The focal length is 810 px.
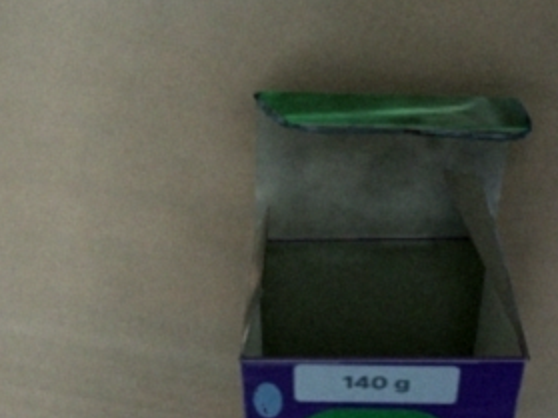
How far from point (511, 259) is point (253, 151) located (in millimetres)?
67

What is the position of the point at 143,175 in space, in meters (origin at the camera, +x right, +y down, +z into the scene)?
(-0.031, -0.008, 0.186)

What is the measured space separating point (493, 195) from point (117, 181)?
86mm

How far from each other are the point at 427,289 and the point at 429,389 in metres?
0.04

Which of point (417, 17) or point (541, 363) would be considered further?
point (541, 363)

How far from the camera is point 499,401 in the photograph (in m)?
0.16

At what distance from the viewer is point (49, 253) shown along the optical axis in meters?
0.20

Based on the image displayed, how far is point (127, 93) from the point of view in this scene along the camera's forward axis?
0.574 ft

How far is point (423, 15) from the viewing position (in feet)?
0.53

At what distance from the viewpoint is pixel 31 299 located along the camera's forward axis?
208 millimetres

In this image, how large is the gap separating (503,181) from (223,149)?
63 mm

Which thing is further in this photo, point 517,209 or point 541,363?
point 541,363

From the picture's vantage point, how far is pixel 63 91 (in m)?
0.17

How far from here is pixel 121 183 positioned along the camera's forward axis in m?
0.19

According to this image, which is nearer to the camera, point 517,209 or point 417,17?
point 417,17

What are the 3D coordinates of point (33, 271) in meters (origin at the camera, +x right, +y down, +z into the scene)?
(-0.061, 0.015, 0.203)

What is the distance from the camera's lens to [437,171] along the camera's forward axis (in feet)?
0.59
